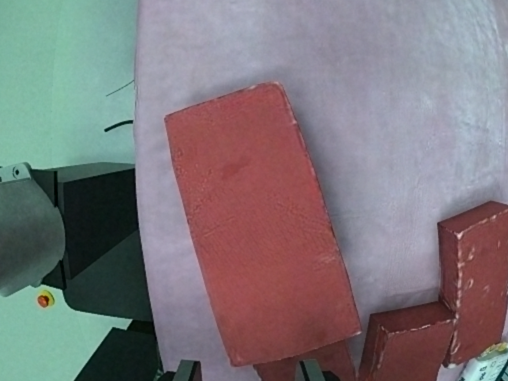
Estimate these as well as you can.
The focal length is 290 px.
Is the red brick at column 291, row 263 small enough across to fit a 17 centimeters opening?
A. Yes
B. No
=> A
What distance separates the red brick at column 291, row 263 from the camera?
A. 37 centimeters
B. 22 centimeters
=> B
